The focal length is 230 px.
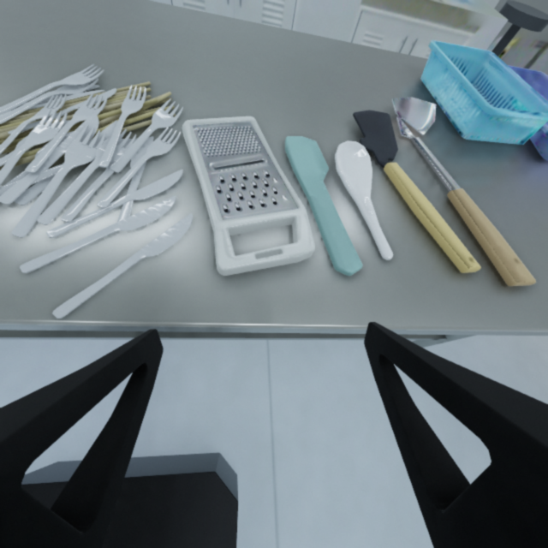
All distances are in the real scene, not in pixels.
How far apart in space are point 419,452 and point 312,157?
0.353m

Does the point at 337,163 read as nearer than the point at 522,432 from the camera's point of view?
No

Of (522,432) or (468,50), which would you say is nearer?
(522,432)

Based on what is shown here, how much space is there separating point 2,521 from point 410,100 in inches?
25.44

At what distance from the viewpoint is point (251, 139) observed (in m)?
0.330

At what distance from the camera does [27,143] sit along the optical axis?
0.261 metres

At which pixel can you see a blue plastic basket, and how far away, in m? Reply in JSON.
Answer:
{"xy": [515, 113], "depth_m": 0.405}

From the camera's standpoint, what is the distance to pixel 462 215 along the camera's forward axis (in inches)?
13.31

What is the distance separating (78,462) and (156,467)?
0.272 metres

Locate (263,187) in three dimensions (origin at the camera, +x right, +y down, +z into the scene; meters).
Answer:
(-0.014, -0.110, 0.290)

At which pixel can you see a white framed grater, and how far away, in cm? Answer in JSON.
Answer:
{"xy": [259, 186], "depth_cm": 28.9}

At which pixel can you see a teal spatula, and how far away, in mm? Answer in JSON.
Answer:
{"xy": [299, 152], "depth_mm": 341}

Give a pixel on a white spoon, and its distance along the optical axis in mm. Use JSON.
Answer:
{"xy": [352, 162], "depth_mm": 356}

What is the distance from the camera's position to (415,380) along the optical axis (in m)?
0.077

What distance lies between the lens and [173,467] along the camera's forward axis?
61.6 centimetres

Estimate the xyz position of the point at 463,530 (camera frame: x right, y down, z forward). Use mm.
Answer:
(51, 69, 61)

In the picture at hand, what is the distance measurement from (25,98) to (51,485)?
776 millimetres

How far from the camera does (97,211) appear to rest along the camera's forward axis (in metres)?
0.253

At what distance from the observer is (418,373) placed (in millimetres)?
75

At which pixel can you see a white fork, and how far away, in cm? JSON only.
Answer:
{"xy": [126, 108], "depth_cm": 31.9}

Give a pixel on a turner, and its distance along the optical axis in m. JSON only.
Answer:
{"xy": [386, 140], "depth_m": 0.391}

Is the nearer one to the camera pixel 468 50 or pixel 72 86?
pixel 72 86

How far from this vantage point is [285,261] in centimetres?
25.0
